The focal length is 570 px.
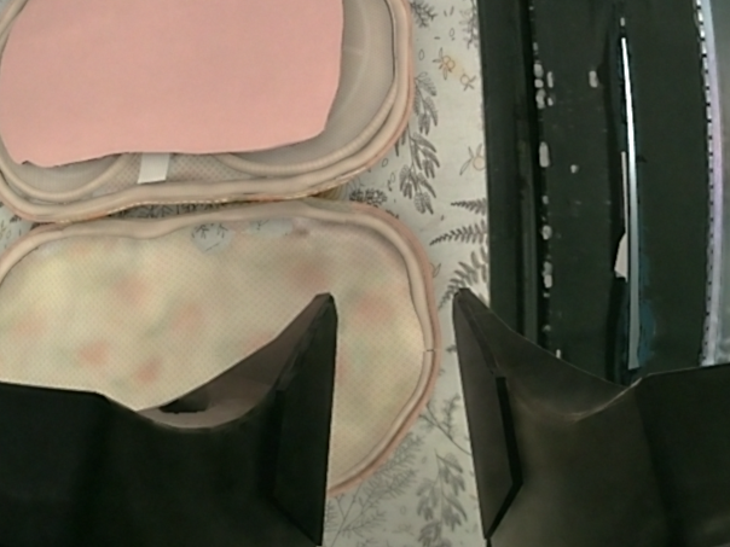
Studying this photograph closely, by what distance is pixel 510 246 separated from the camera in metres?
0.36

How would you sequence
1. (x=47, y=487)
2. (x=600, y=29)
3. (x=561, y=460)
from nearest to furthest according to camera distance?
1. (x=47, y=487)
2. (x=561, y=460)
3. (x=600, y=29)

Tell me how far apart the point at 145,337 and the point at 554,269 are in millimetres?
269

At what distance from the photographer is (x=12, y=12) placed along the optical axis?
1.083 feet

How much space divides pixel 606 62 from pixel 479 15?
87 millimetres

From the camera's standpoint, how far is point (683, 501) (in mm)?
30

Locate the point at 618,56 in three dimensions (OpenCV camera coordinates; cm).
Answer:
(16.0, -13.5, 31.7)

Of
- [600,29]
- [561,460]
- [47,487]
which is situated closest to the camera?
[47,487]

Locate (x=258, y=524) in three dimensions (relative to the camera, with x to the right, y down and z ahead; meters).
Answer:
(-0.015, 0.035, 0.073)

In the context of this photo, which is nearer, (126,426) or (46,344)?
(126,426)

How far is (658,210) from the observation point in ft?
1.10

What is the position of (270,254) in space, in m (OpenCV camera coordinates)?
(-0.061, -0.012, 0.362)

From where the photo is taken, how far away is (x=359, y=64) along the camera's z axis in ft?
1.02

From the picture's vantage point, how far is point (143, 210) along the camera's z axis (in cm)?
36.5

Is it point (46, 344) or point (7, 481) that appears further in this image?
point (46, 344)

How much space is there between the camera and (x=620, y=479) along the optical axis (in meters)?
0.04

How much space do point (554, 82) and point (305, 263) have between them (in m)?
0.19

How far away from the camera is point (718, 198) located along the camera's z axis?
12.96 inches

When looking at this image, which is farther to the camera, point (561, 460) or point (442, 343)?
point (442, 343)

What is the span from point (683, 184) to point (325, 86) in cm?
23.7

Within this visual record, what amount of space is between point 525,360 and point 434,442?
31.2cm

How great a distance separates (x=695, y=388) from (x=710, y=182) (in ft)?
1.20

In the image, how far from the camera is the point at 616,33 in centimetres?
31.3
